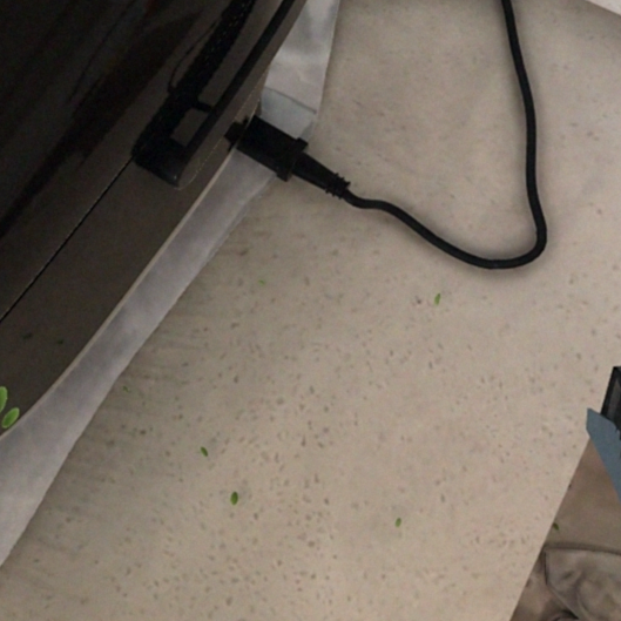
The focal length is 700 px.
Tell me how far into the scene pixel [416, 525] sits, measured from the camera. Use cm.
37.2 centimetres

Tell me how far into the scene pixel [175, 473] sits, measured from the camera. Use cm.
37.4 centimetres

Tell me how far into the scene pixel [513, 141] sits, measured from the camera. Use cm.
42.5 centimetres

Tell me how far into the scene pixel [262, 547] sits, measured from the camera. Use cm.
36.7 centimetres

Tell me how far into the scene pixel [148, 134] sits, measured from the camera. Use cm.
23.8 centimetres

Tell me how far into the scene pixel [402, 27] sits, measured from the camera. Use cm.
44.1 centimetres

